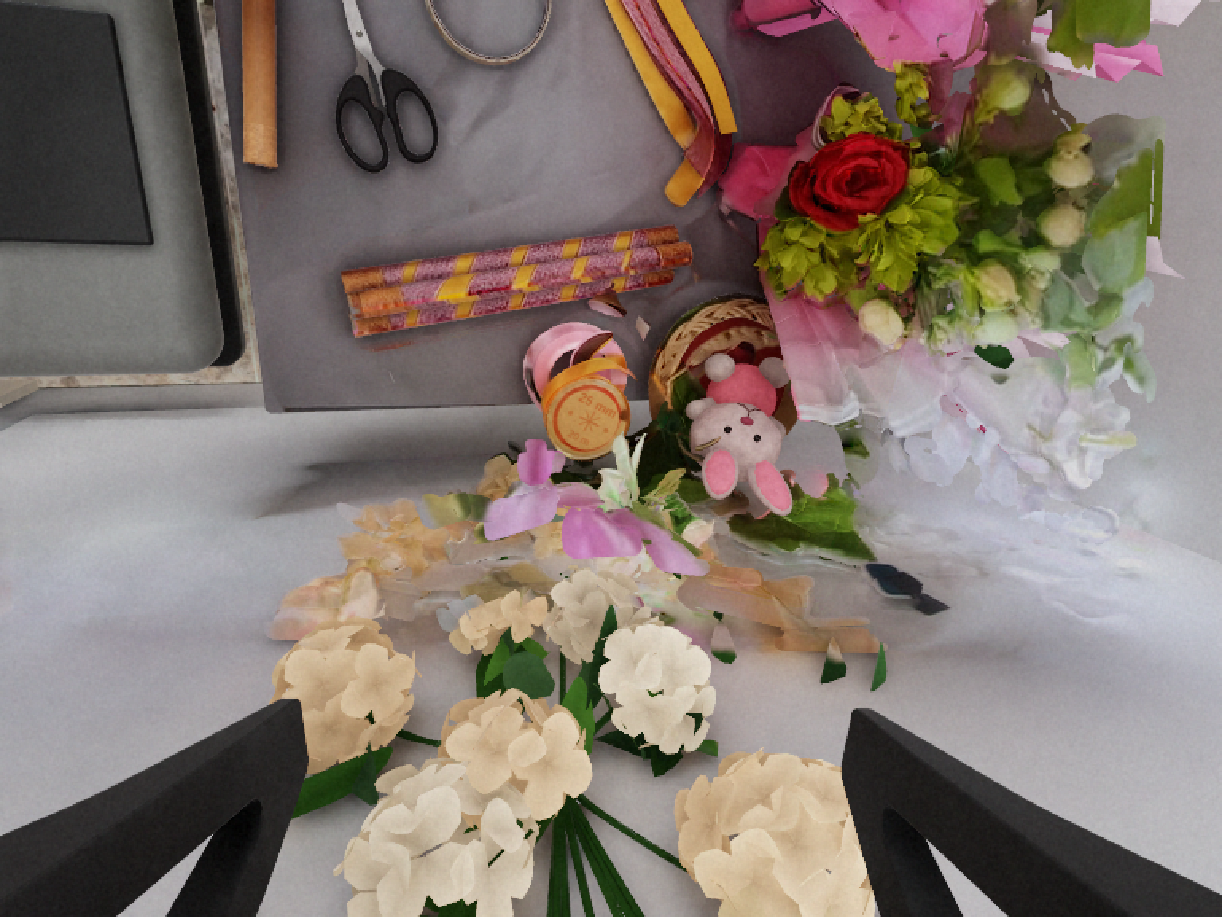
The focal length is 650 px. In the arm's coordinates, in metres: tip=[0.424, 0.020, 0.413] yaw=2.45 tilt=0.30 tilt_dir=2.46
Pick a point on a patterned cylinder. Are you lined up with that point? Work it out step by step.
Patterned cylinder: pixel (373, 306)
Spot straight below the gripper: (425, 339)
Gap right in the image ≈ -0.035 m
Gap up in the image ≈ 0.027 m
Image right, in the arm's axes = (cos(yaw), sin(yaw)) = (cos(2.45), sin(2.45)) = (-0.770, 0.638)
Image up, in the arm's axes = (-sin(yaw), cos(yaw)) = (-0.638, -0.770)
Move = gap right * image right + gap up * image up = -0.035 * (-0.770, 0.638) + 0.027 * (-0.638, -0.770) = (0.010, -0.043) m
Target = tip + move = (0.424, 0.020) + (0.010, -0.043) = (0.434, -0.023) m
Length of the move = sqrt(0.010^2 + (-0.043)^2) = 0.044 m
Lined up (within 0.02 m)? 0.044 >= 0.02, so no
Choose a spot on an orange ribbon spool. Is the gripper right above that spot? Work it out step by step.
Orange ribbon spool: pixel (575, 429)
Spot straight below the gripper: (425, 339)
Gap right in the image ≈ 0.097 m
Gap up in the image ≈ -0.055 m
Image right, in the arm's axes = (cos(yaw), sin(yaw)) = (cos(2.45), sin(2.45)) = (-0.770, 0.638)
Image up, in the arm's axes = (-sin(yaw), cos(yaw)) = (-0.638, -0.770)
Move = gap right * image right + gap up * image up = 0.097 * (-0.770, 0.638) + (-0.055) * (-0.638, -0.770) = (-0.040, 0.104) m
Target = tip + move = (0.424, 0.020) + (-0.040, 0.104) = (0.384, 0.124) m
Length of the move = sqrt((-0.040)^2 + 0.104^2) = 0.111 m
Lined up (within 0.02 m)? 0.111 >= 0.02, so no
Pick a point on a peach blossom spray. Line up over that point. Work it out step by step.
Peach blossom spray: pixel (479, 788)
Spot straight below the gripper: (425, 339)
Gap right in the image ≈ -0.008 m (as if seen from straight overhead; perspective puts the point's pixel right of the landing spot)
Gap up in the image ≈ -0.090 m
Image right, in the arm's axes = (cos(yaw), sin(yaw)) = (cos(2.45), sin(2.45)) = (-0.770, 0.638)
Image up, in the arm's axes = (-sin(yaw), cos(yaw)) = (-0.638, -0.770)
Move = gap right * image right + gap up * image up = -0.008 * (-0.770, 0.638) + (-0.090) * (-0.638, -0.770) = (0.064, 0.064) m
Target = tip + move = (0.424, 0.020) + (0.064, 0.064) = (0.488, 0.084) m
Length of the move = sqrt(0.064^2 + 0.064^2) = 0.091 m
Already lined up (within 0.02 m)? 0.091 >= 0.02, so no
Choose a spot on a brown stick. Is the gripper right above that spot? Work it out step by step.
Brown stick: pixel (253, 102)
Spot straight below the gripper: (425, 339)
Gap right in the image ≈ -0.094 m
Gap up in the image ≈ 0.144 m
Image right, in the arm's axes = (cos(yaw), sin(yaw)) = (cos(2.45), sin(2.45)) = (-0.770, 0.638)
Image up, in the arm's axes = (-sin(yaw), cos(yaw)) = (-0.638, -0.770)
Move = gap right * image right + gap up * image up = -0.094 * (-0.770, 0.638) + 0.144 * (-0.638, -0.770) = (-0.019, -0.171) m
Target = tip + move = (0.424, 0.020) + (-0.019, -0.171) = (0.405, -0.151) m
Length of the move = sqrt((-0.019)^2 + (-0.171)^2) = 0.172 m
Lined up (within 0.02 m)? 0.172 >= 0.02, so no
